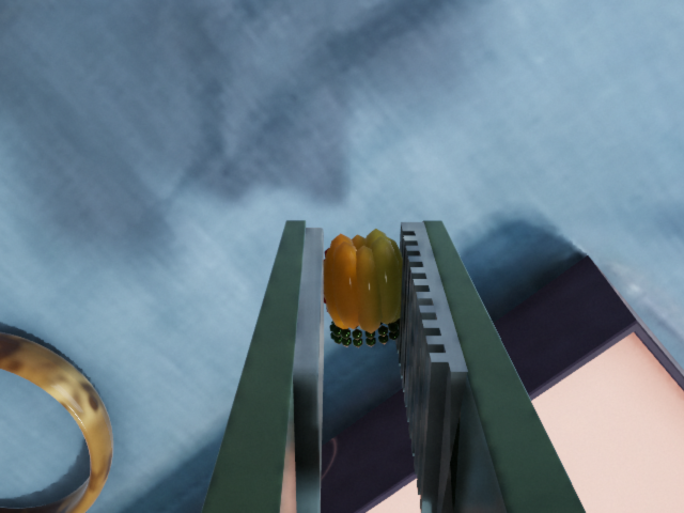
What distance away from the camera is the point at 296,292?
0.338ft

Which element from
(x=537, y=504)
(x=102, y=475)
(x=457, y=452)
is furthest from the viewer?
(x=102, y=475)

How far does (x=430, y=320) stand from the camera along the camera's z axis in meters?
0.10

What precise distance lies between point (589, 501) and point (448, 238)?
11.9 centimetres

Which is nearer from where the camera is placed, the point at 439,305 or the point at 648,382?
the point at 439,305

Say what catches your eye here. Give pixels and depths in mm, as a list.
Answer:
- brown mottled bangle [65,374]: 178 mm
- orange ring [361,283]: 122 mm

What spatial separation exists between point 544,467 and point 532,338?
9.8cm

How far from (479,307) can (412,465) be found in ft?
0.25

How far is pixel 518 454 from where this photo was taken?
72 millimetres

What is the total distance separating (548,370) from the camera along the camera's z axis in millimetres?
155

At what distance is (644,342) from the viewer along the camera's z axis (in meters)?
0.15

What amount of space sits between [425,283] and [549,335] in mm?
67

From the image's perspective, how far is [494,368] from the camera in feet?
0.28

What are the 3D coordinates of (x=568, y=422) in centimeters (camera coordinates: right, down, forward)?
(5.8, 4.3, 19.2)

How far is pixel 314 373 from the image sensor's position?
0.09m

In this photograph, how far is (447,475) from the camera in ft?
0.29

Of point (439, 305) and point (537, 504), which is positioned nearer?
point (537, 504)

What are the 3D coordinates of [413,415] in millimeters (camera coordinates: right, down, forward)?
(10, 23, 107)
